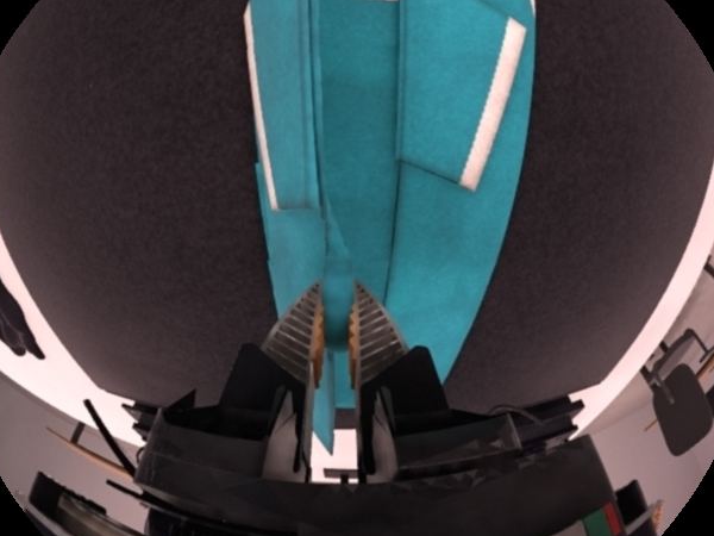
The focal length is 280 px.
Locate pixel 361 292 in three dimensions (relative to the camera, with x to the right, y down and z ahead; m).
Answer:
(0.001, 0.009, 0.101)

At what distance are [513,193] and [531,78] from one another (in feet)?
0.257

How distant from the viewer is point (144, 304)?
22.2 centimetres

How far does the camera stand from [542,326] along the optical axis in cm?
24.9

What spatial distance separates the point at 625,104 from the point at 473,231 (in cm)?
17.8

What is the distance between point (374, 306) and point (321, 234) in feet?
0.116

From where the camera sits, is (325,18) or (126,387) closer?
(325,18)

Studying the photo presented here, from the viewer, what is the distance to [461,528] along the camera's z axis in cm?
2.1

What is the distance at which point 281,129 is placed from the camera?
9.4 cm

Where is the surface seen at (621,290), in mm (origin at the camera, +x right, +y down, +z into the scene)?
(311, 27, 228)

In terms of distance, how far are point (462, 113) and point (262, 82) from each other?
0.106 metres

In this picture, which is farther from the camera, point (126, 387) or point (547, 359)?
point (126, 387)

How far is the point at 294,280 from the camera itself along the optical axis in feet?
0.482

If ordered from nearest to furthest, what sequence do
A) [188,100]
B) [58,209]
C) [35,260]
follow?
[188,100]
[58,209]
[35,260]

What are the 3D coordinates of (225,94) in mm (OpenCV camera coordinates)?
(-77, -102, 133)

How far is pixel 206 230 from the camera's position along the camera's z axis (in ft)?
0.598

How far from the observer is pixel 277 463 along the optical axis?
3.4 cm

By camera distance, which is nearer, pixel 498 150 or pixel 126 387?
pixel 498 150

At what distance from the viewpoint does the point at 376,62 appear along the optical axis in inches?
4.87

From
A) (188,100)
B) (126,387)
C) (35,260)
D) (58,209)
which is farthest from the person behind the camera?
(126,387)

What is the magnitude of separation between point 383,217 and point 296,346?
0.117 metres

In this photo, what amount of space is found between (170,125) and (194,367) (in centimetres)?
25.7

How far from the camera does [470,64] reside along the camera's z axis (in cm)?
11.8
